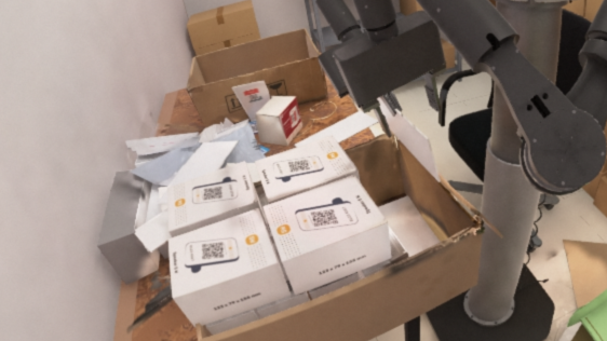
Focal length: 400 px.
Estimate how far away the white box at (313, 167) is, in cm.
67.7
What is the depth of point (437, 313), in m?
1.505
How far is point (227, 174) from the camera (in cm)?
69.1
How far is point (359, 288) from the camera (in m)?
0.549
